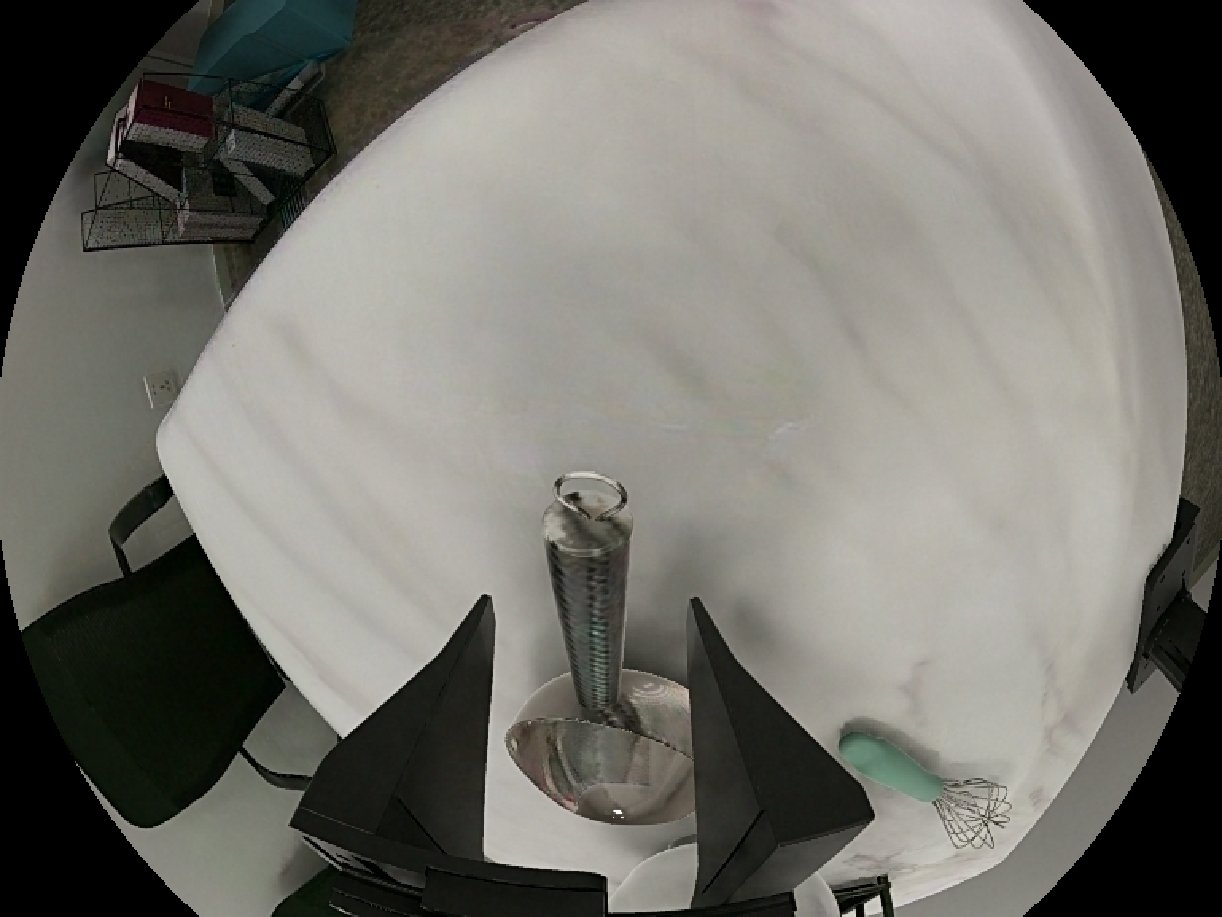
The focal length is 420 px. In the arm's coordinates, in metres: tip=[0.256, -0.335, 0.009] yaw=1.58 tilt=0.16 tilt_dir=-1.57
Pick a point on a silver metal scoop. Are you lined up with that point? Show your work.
Silver metal scoop: pixel (607, 755)
Going straight down, the gripper lands at: (592, 603)
Error right in the image ≈ -0.002 m
Error up in the image ≈ -0.147 m
Image right, in the arm's axes = (cos(yaw), sin(yaw)) = (cos(1.58), sin(1.58)) = (-0.009, 1.000)
Image up, in the arm's axes = (-sin(yaw), cos(yaw)) = (-1.000, -0.009)
Move = error right * image right + error up * image up = -0.002 * (-0.009, 1.000) + (-0.147) * (-1.000, -0.009) = (0.147, -0.001) m
Goal = tip + move = (0.256, -0.335) + (0.147, -0.001) = (0.403, -0.336) m
Distance to move = sqrt(0.147^2 + (-0.001)^2) = 0.147 m
Lined up (within 0.02 m)? 0.147 >= 0.02, so no
